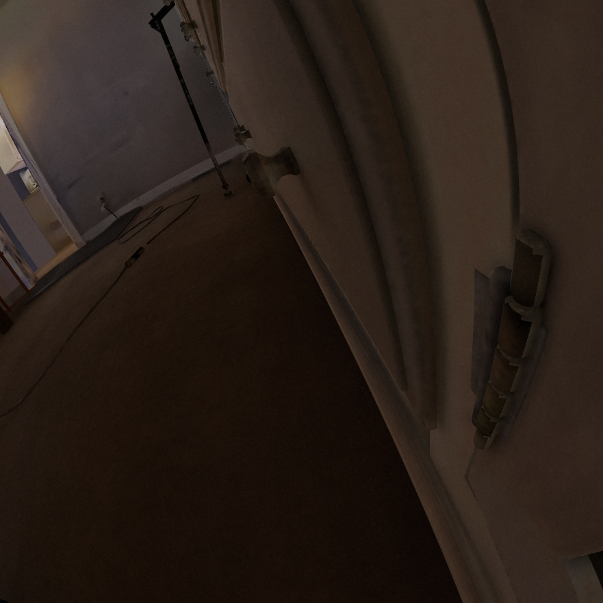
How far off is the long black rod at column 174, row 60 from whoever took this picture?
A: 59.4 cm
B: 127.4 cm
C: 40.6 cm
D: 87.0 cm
D
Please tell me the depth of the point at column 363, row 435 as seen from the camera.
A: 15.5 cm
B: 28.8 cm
B
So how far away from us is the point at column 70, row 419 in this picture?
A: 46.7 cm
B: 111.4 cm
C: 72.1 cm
A
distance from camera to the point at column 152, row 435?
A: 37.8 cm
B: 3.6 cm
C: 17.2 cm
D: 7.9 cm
A
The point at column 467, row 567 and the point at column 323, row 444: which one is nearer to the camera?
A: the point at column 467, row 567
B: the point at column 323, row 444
A
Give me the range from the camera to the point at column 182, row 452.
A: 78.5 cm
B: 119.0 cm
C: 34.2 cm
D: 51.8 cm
C
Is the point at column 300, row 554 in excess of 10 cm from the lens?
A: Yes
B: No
A
